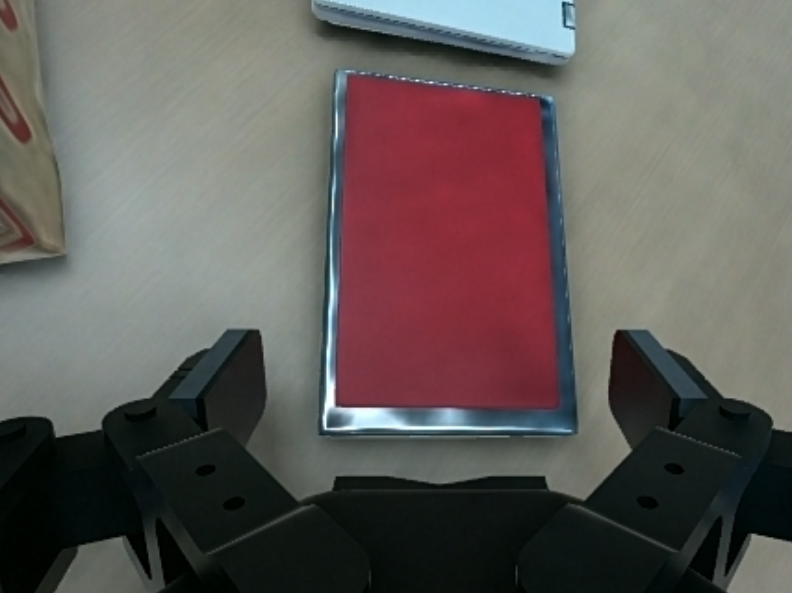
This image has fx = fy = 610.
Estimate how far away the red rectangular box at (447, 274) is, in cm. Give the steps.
Real size ~ 12.2 cm
Edges: (447, 83), (447, 437)
Size in the image = 437 - 83 = 354 px
Depth = focal length * real size / size in the image = 610 * 12.2 / 354 = 21.0 cm
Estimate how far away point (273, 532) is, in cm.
6.5
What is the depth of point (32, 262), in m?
0.18
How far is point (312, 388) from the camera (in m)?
0.19
